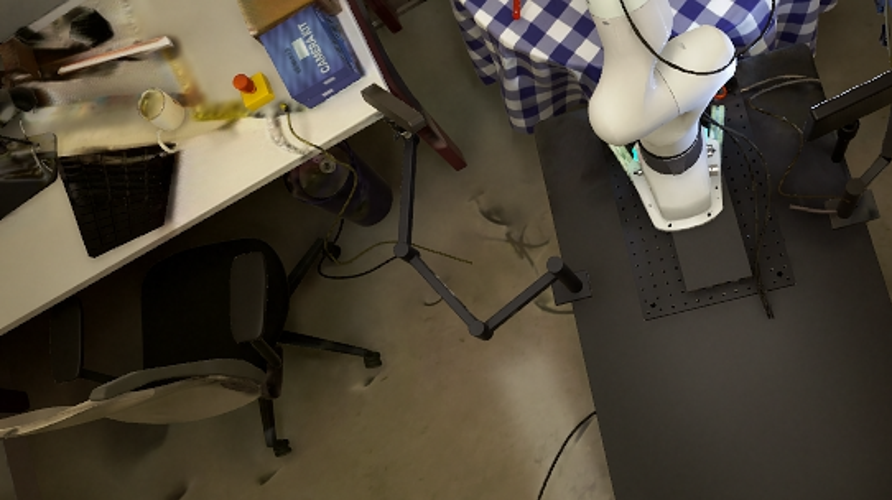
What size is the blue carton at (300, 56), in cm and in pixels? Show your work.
Real size ≈ 16.0 cm
Endpoints: (276, 70), (335, 38)
Apparent size = √((335 − 276)² + (70 − 38)²) = 67 px
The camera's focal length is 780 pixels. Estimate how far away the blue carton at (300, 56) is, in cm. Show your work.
Depth = focal length × real size / apparent size = 780 × 16.0 / 67 = 186.3 cm
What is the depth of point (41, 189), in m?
2.052
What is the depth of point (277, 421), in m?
2.598
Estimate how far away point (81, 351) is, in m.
2.070
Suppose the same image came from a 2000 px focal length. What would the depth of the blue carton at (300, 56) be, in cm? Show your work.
Depth = focal length × real size / apparent size = 2000 × 16.0 / 67 = 477.6 cm
